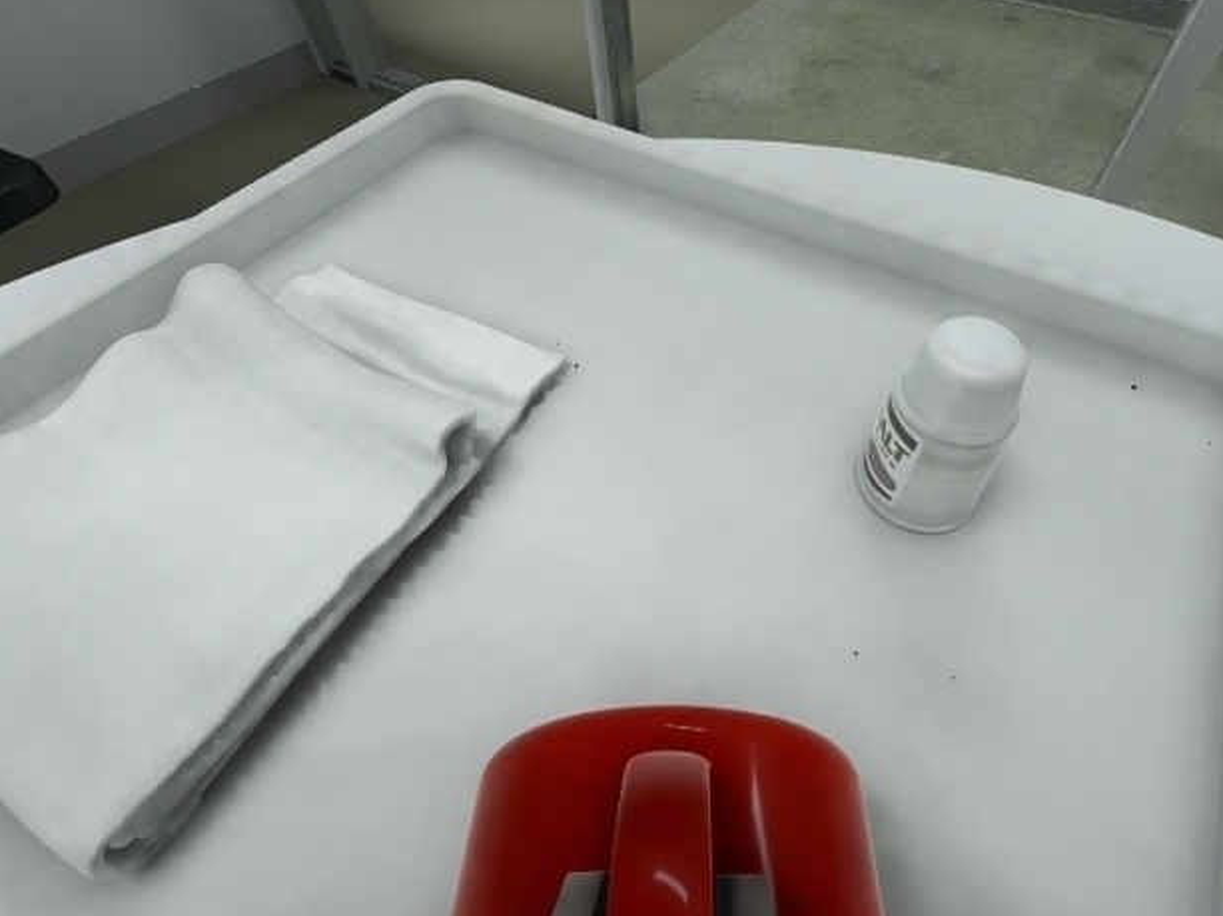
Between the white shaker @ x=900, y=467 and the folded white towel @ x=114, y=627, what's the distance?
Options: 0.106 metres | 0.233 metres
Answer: 0.233 metres
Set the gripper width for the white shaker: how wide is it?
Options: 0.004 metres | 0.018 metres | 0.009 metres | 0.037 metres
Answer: 0.037 metres
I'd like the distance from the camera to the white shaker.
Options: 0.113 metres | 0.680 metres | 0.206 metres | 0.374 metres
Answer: 0.206 metres
